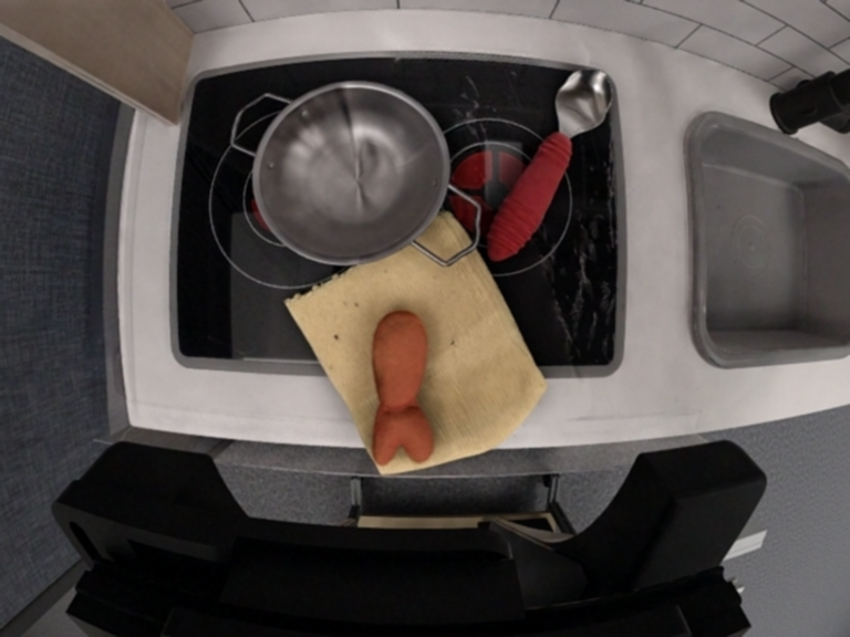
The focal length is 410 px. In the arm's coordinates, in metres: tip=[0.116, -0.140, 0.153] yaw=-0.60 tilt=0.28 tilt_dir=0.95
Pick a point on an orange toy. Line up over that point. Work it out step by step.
Orange toy: at (397, 384)
Where the gripper would land: (423, 467)
Offset right in the image: about -0.012 m
Offset up in the image: about 0.046 m
Image right, in the arm's axes = (cos(yaw), sin(yaw)) = (cos(-0.60), sin(-0.60)) = (0.825, -0.565)
Image up, in the arm's axes = (-sin(yaw), cos(yaw)) = (0.565, 0.825)
Move = offset right * image right + offset up * image up = -0.012 * (0.825, -0.565) + 0.046 * (0.565, 0.825) = (0.016, 0.045) m
Goal = tip + move = (0.116, -0.140) + (0.016, 0.045) = (0.132, -0.095) m
Length of the move = sqrt(0.016^2 + 0.045^2) = 0.048 m
Lined up to begin with (within 0.02 m)? 0.048 >= 0.02, so no
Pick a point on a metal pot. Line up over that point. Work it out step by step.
Metal pot: at (384, 169)
Where the gripper would land: (423, 467)
Offset right in the image: about -0.021 m
Offset up in the image: about 0.158 m
Image right, in the arm's axes = (cos(yaw), sin(yaw)) = (cos(-0.60), sin(-0.60)) = (0.825, -0.565)
Image up, in the arm's axes = (-sin(yaw), cos(yaw)) = (0.565, 0.825)
Move = offset right * image right + offset up * image up = -0.021 * (0.825, -0.565) + 0.158 * (0.565, 0.825) = (0.072, 0.142) m
Goal = tip + move = (0.116, -0.140) + (0.072, 0.142) = (0.188, 0.002) m
Length of the move = sqrt(0.072^2 + 0.142^2) = 0.159 m
Lined up to begin with (within 0.02 m)? 0.159 >= 0.02, so no
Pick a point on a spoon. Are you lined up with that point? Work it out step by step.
Spoon: at (522, 217)
Where the gripper would land: (423, 467)
Offset right in the image: about 0.052 m
Offset up in the image: about 0.129 m
Image right, in the arm's axes = (cos(yaw), sin(yaw)) = (cos(-0.60), sin(-0.60)) = (0.825, -0.565)
Image up, in the arm's axes = (-sin(yaw), cos(yaw)) = (0.565, 0.825)
Move = offset right * image right + offset up * image up = 0.052 * (0.825, -0.565) + 0.129 * (0.565, 0.825) = (0.116, 0.077) m
Goal = tip + move = (0.116, -0.140) + (0.116, 0.077) = (0.232, -0.063) m
Length of the move = sqrt(0.116^2 + 0.077^2) = 0.139 m
Lined up (within 0.02 m)? 0.139 >= 0.02, so no
